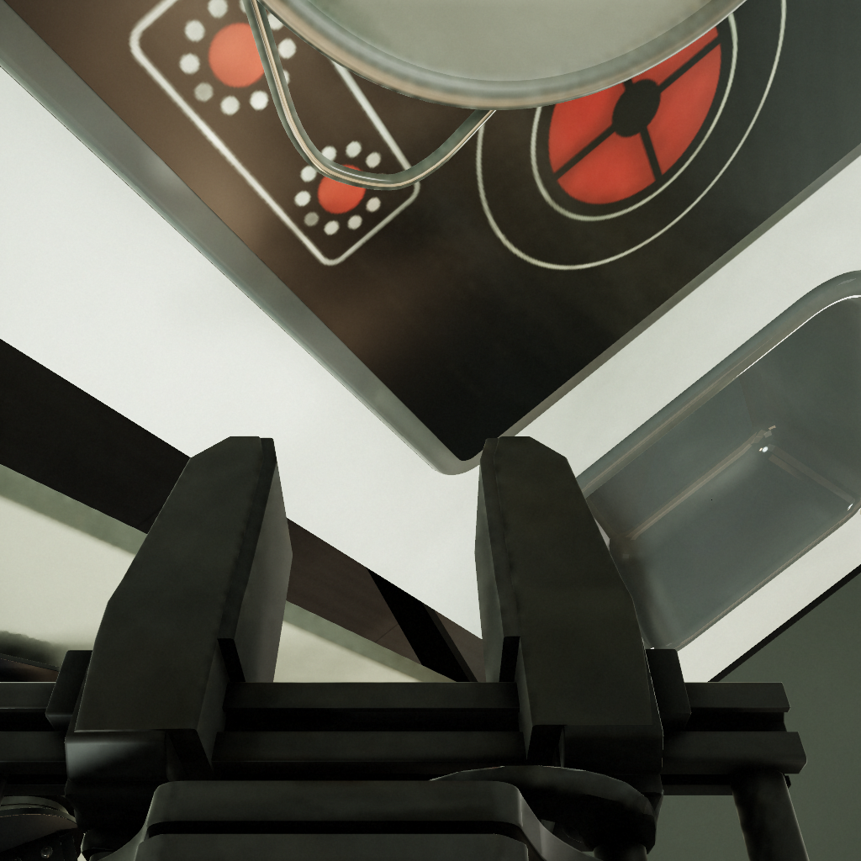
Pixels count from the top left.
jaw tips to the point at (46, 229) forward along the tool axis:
5 centimeters
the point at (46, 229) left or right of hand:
Left
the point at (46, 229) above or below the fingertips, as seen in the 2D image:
Above
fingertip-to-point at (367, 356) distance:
9 centimeters
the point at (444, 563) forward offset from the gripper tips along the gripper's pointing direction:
10 centimeters
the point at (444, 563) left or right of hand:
Right
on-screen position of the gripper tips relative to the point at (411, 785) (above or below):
Above
